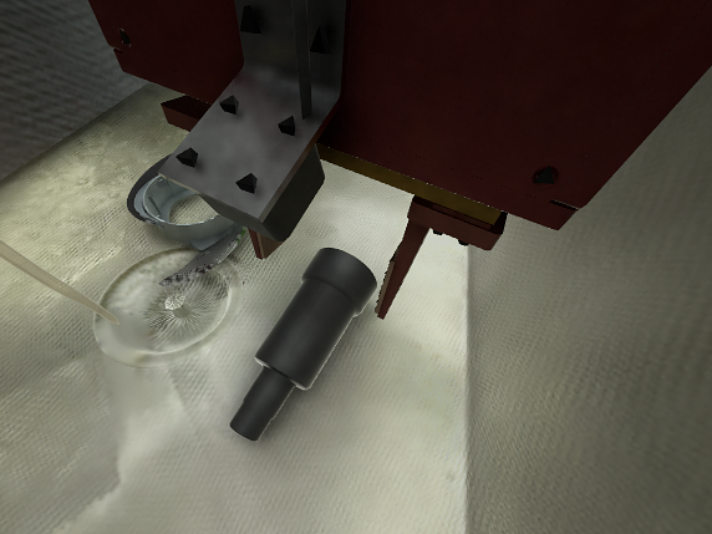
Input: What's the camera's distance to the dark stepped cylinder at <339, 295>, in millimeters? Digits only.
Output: 165
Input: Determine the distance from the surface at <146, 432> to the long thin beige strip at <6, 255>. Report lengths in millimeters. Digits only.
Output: 104
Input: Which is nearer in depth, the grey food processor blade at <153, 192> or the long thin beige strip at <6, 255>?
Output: long thin beige strip
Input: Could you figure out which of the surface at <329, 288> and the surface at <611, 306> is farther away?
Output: surface at <329, 288>
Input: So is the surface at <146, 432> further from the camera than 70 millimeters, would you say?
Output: yes
